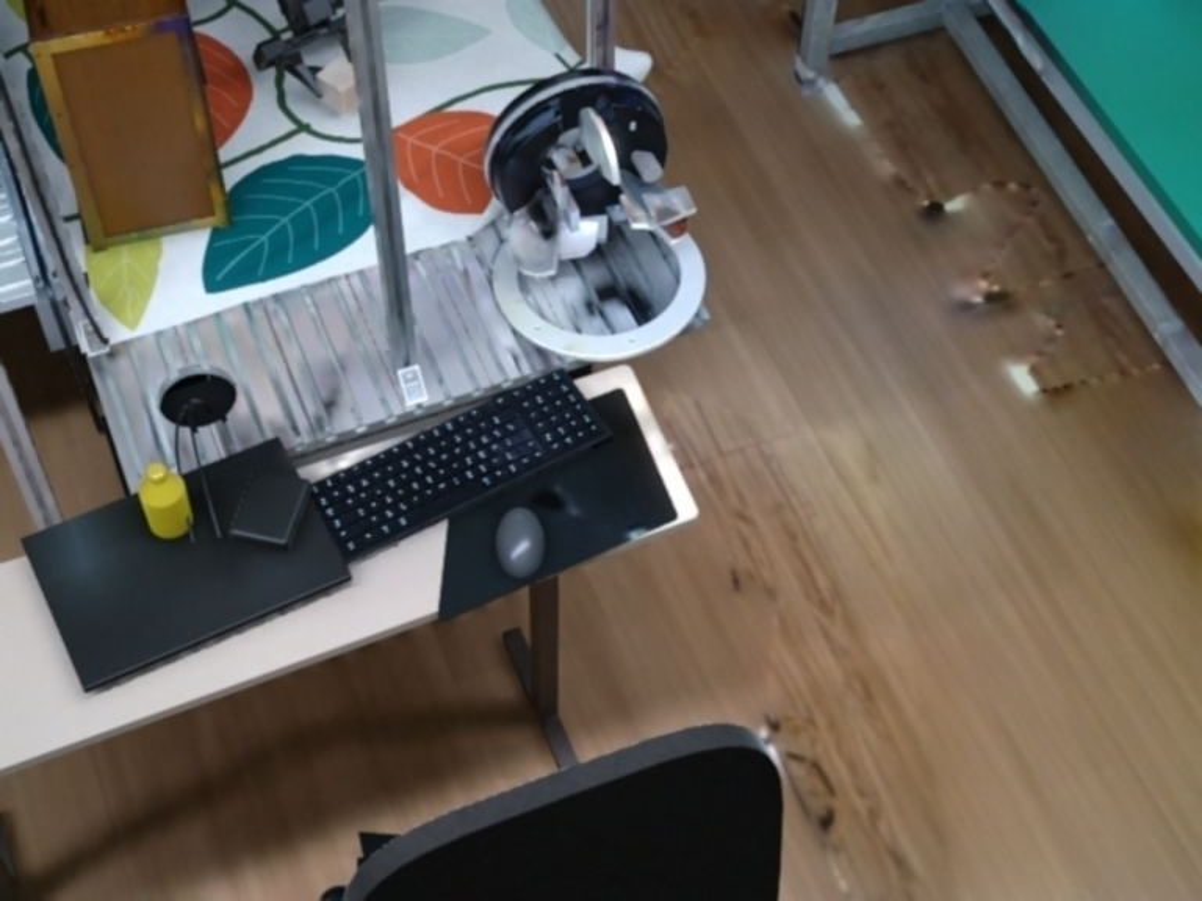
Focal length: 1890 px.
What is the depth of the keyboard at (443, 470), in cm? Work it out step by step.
True size ≈ 37.7 cm
Edge pixels: (325, 526), (589, 403)
Apparent size = √((589 − 325)² + (526 − 403)²) = 291 px
Depth = focal length × true size ÷ apparent size = 1890 × 37.7 ÷ 291 = 244.9 cm
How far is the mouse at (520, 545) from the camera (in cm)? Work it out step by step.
True size ≈ 8.9 cm
Edge pixels: (520, 508), (520, 578)
Apparent size = 578 − 508 = 70 px
Depth = focal length × true size ÷ apparent size = 1890 × 8.9 ÷ 70 = 240.3 cm
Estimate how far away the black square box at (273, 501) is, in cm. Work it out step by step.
True size ≈ 10.2 cm
Edge pixels: (256, 547), (284, 473)
Apparent size = √((284 − 256)² + (547 − 473)²) = 79 px
Depth = focal length × true size ÷ apparent size = 1890 × 10.2 ÷ 79 = 244.0 cm
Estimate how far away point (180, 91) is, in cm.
240.3
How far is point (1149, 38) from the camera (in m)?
2.885
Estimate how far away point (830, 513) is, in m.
3.254
